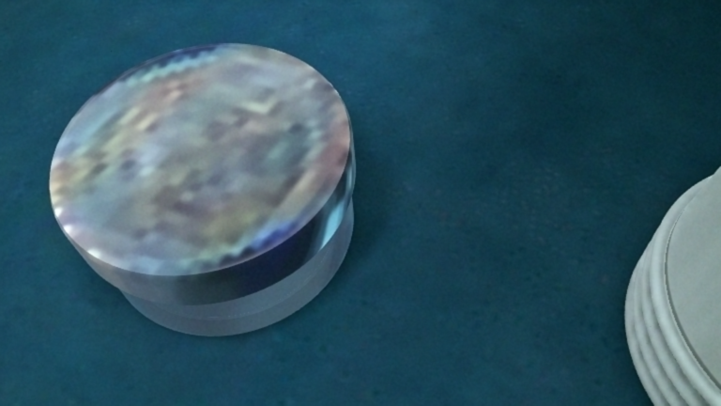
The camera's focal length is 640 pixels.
[request] Give me the range from the camera to the surface at [295, 259].
[reply] It's 13.0 cm away.
[request] Checking: how far is the surface at [191, 117] from my camera right now?
[reply] Approximately 14.4 cm.
[request] distance the surface at [237, 81] and the surface at [145, 102]
[reply] Best guess: 2.2 cm.
[request] Report the point-to-point distance between the surface at [61, 210] and the surface at [677, 266].
[reply] About 12.3 cm, straight-line.
[request] Give me the range from the camera to the surface at [172, 300].
[reply] Approximately 12.8 cm.
[request] Now determine: the surface at [237, 81] or the surface at [677, 266], which is farther from the camera?
[reply] Looks like the surface at [237, 81].
[request] Is the surface at [145, 102] out past 8 cm from the camera?
[reply] yes
[request] At what distance from the camera does the surface at [61, 210] appear?
[reply] About 13.1 cm from the camera.
